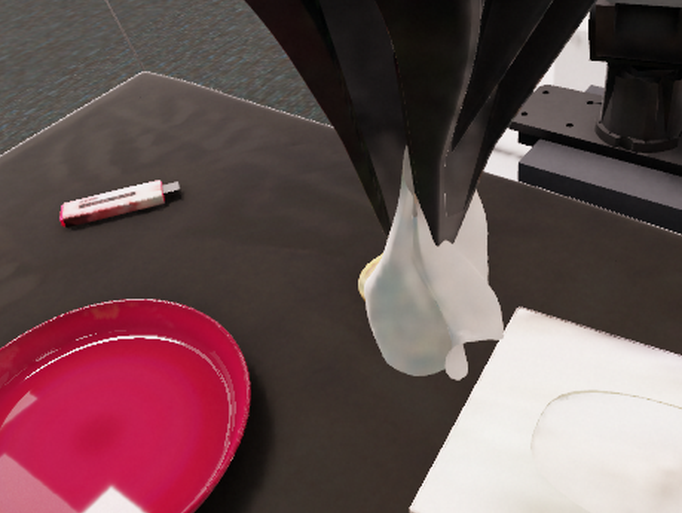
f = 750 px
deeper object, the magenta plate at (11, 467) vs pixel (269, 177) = pixel (269, 177)
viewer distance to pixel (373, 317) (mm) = 237
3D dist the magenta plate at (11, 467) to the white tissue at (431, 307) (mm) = 324
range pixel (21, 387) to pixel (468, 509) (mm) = 318
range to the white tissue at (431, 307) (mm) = 211
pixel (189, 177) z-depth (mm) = 641
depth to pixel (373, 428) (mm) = 428
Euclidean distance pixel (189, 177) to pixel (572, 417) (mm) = 424
